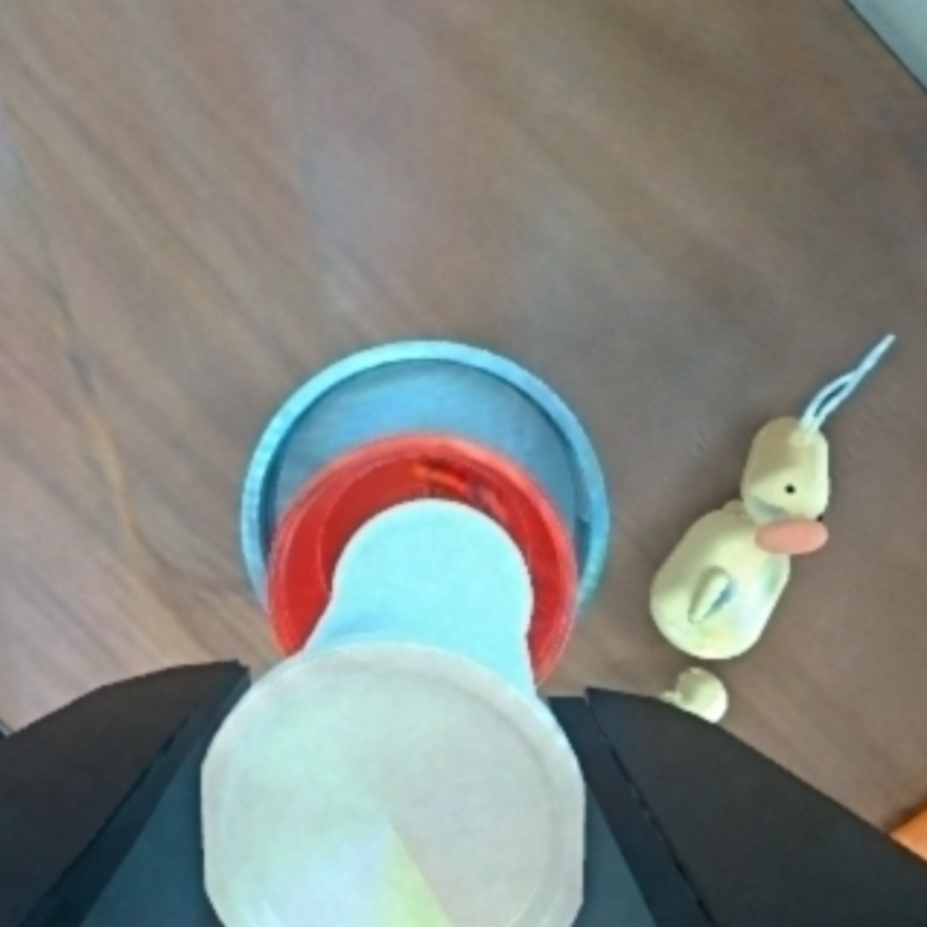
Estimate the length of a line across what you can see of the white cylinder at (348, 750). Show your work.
True span ~ 2.6 cm
Opposite edges: (207, 750), (574, 750)
Span in the image = 574 - 207 = 367 px
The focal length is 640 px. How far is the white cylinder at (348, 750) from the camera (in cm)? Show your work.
Distance = focal length * true span / span in the image = 640 * 2.6 / 367 = 4.5 cm
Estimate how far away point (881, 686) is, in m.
0.198
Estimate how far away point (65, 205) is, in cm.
18.5
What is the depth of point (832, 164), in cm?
18.5
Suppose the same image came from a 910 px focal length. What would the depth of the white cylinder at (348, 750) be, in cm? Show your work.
Distance = focal length * true span / span in the image = 910 * 2.6 / 367 = 6.4 cm
